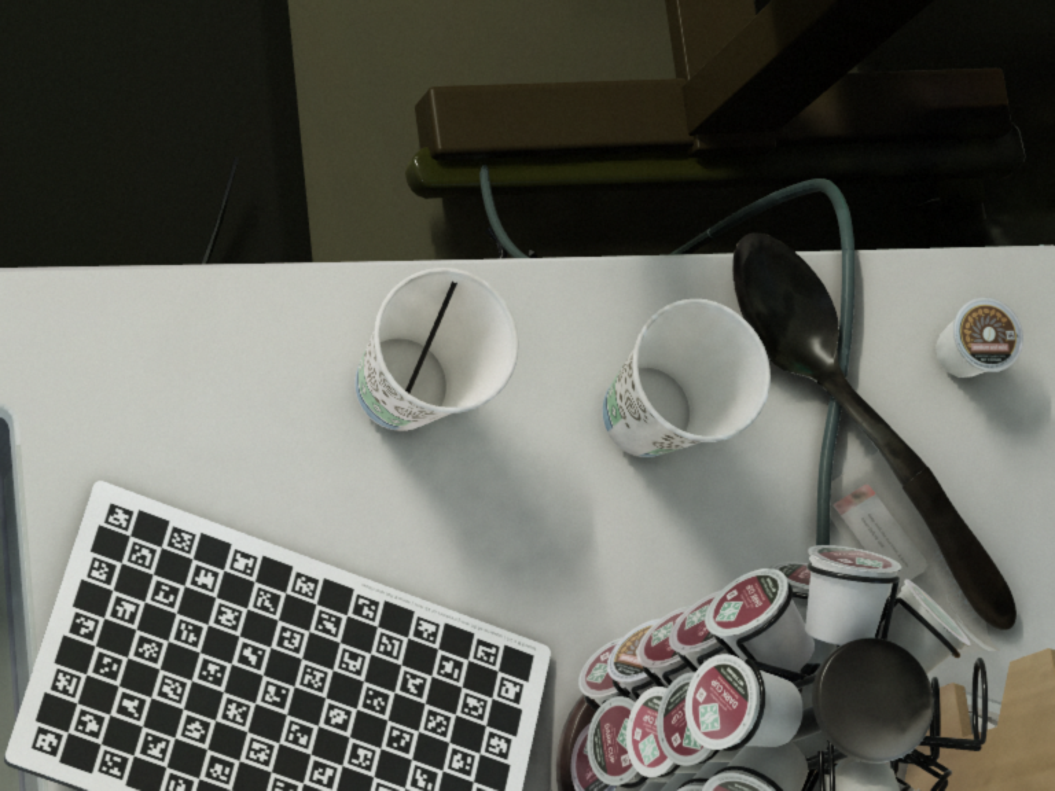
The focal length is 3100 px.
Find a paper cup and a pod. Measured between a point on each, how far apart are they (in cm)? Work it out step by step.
Paper cup: at (716, 363), depth ~ 193.9 cm
Pod: at (758, 596), depth ~ 165.3 cm
Gap in the image plane ~ 12.8 cm
Depth gap = 193.9 - 165.3 = 28.6 cm
Total distance = sqrt(gap in the image plane**2 + depth gap**2) = sqrt(12.8**2 + 28.6**2) = 31.3 cm
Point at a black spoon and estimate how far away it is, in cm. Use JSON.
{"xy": [786, 305], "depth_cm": 202.4}
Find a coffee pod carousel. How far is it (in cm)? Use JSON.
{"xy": [859, 710], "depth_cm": 160.6}
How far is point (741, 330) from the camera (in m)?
1.897
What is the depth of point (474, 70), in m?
2.966
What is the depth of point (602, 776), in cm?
177.7
